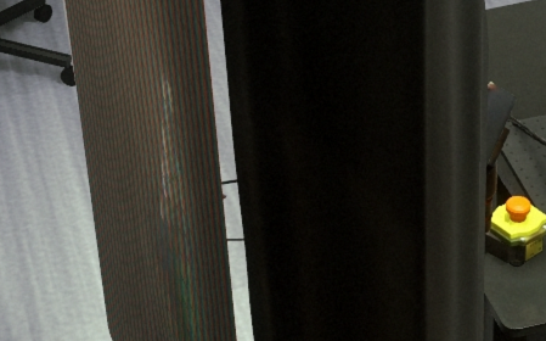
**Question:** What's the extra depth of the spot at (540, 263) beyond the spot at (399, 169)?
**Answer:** 0.95 meters.

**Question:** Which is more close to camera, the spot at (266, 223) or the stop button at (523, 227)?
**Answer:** The spot at (266, 223).

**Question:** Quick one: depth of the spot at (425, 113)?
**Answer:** 1.67 meters.

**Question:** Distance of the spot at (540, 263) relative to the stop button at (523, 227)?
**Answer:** 0.07 meters.

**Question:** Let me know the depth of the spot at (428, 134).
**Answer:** 1.65 meters.

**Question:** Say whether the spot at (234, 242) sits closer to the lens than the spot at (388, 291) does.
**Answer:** No.

